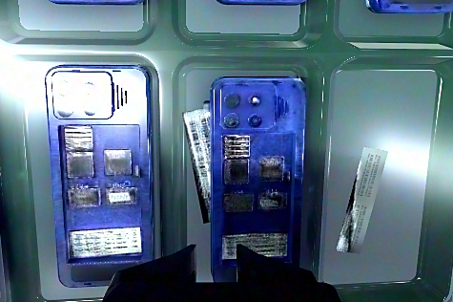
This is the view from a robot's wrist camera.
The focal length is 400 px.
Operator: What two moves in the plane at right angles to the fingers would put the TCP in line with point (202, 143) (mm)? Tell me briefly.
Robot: Roughly 9 mm to the left and 45 mm up.
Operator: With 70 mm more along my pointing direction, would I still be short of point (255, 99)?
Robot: no
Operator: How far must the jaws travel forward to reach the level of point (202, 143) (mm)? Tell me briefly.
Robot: Roughly 51 mm ahead of the tips.
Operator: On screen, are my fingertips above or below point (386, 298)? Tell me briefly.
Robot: The fingertips appear above point (386, 298) in the frame.
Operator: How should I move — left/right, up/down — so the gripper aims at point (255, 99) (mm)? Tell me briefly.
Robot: Just 21 mm to the right and 73 mm up.
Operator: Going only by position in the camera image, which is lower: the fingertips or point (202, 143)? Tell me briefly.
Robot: The fingertips are lower in the camera image.
